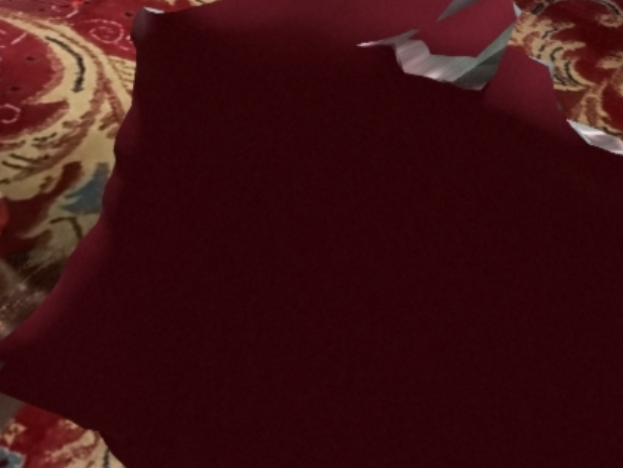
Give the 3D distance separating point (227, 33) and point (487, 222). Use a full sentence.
distance from point (227, 33) to point (487, 222) is roughly 10.7 cm
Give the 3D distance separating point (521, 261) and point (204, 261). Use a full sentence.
distance from point (521, 261) to point (204, 261) is roughly 14.8 cm
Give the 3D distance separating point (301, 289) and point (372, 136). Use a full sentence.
distance from point (301, 289) to point (372, 136) is roughly 8.4 cm
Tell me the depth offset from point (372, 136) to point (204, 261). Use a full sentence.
Subtracting the depth of point (372, 136) from that of point (204, 261) gives 8.4 cm.
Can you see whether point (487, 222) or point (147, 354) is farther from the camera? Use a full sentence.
Comparing how far point (487, 222) and point (147, 354) are from the camera, the farther is point (147, 354).
